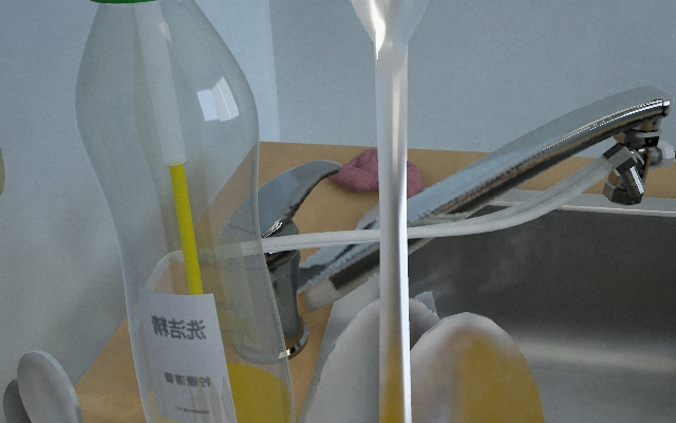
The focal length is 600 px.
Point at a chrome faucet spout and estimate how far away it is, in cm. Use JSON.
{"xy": [594, 124], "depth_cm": 33.3}
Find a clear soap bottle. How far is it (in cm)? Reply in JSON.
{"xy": [174, 173], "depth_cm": 21.1}
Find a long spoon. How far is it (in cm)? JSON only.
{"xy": [394, 24], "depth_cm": 8.0}
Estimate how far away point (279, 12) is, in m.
0.946
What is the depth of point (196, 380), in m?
0.260
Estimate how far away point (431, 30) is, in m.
0.919
